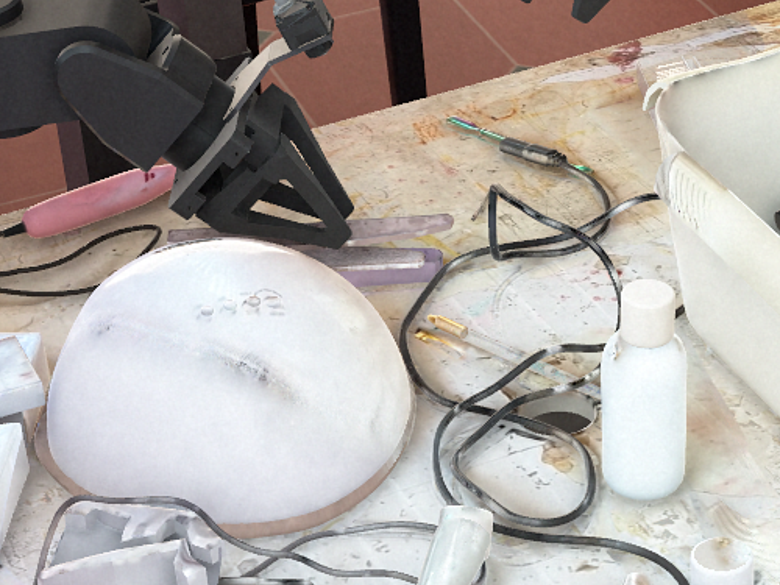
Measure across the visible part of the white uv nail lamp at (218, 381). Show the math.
Physical size ≈ 19.2 cm
Opposite edges: (65, 341), (411, 432)
Apparent size = sqrt((411 - 65)^2 + (432 - 341)^2) = 358 px
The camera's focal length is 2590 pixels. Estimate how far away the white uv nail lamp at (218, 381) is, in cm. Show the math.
Distance = focal length * physical size / apparent size = 2590 * 19.2 / 358 = 138.9 cm
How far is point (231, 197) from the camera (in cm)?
148.6
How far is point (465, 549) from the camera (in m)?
1.26
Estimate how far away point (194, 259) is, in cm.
138.4
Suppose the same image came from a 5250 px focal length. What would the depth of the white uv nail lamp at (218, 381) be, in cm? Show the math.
Distance = focal length * physical size / apparent size = 5250 * 19.2 / 358 = 281.6 cm
